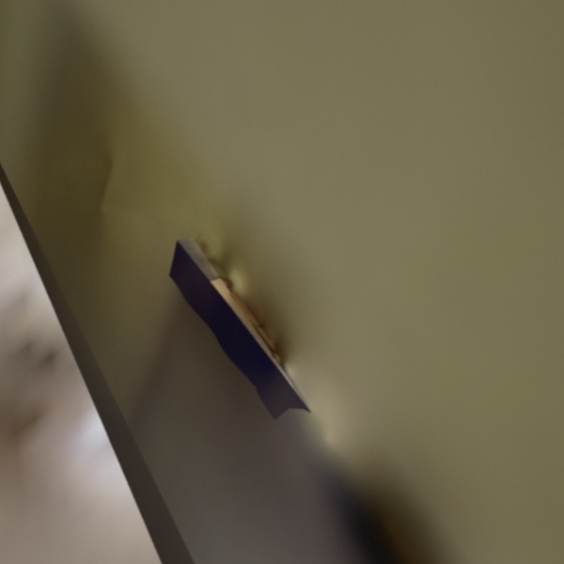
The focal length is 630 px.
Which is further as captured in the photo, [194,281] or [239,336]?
[194,281]

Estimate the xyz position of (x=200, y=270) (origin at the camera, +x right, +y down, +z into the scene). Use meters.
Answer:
(-0.191, -0.028, 1.481)

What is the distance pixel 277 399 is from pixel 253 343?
0.436 feet

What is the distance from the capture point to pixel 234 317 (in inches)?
55.66

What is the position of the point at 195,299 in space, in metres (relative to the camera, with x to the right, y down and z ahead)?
(-0.208, 0.042, 1.516)

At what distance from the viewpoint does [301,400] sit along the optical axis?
1.288 m

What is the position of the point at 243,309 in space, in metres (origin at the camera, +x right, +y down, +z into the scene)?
(-0.085, 0.062, 1.400)

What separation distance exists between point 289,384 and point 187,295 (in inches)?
15.04

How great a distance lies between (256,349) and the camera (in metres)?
1.376

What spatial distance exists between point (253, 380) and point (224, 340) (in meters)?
0.119

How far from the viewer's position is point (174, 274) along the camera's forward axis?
157.4cm

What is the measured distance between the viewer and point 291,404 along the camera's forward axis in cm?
131.5

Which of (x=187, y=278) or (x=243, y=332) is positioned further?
(x=187, y=278)

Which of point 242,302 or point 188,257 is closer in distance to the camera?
point 242,302

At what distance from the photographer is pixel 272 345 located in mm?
1346

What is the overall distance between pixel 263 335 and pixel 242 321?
0.218 ft

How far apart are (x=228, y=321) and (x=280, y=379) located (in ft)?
0.644

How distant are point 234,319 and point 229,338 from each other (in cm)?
5.5

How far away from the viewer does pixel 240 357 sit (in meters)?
1.426

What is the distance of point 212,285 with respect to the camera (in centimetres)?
145.5

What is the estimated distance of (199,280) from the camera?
1.490 m
